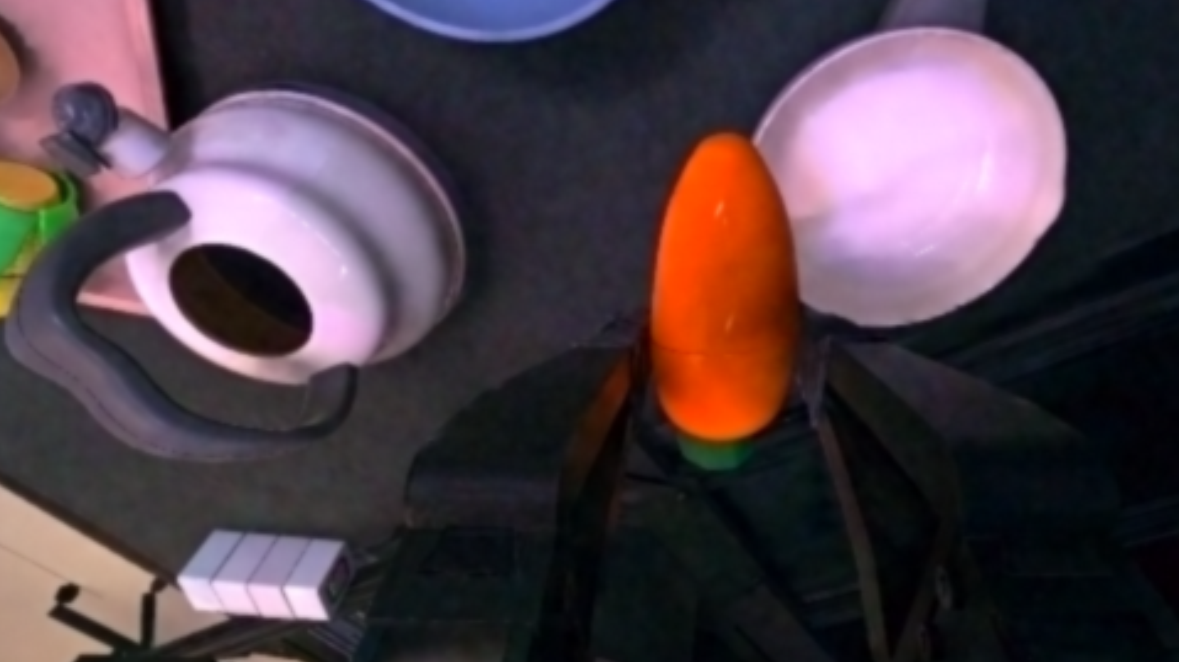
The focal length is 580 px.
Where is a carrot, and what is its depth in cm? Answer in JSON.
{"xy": [737, 392], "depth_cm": 12.9}
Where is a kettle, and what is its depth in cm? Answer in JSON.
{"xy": [227, 237], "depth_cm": 19.9}
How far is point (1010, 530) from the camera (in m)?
0.071
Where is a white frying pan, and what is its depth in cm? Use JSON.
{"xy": [884, 143], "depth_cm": 23.8}
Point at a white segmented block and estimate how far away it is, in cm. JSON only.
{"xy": [230, 589], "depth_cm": 37.4}
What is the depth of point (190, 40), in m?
0.229
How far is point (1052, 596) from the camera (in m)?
0.064
